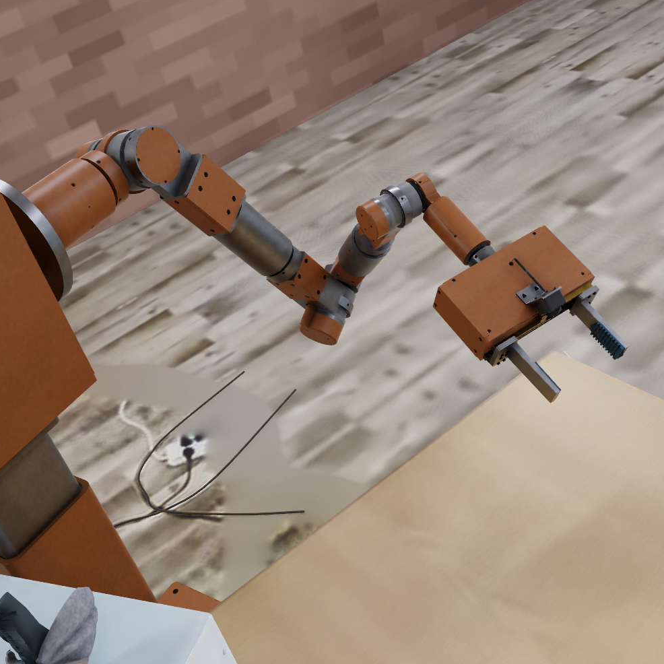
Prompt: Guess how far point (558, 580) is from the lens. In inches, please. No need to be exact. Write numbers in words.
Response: thirty-six inches

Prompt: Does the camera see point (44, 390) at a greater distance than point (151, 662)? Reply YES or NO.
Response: YES

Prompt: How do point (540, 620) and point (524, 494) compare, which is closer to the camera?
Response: point (540, 620)

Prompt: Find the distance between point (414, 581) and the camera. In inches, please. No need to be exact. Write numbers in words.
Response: thirty-eight inches

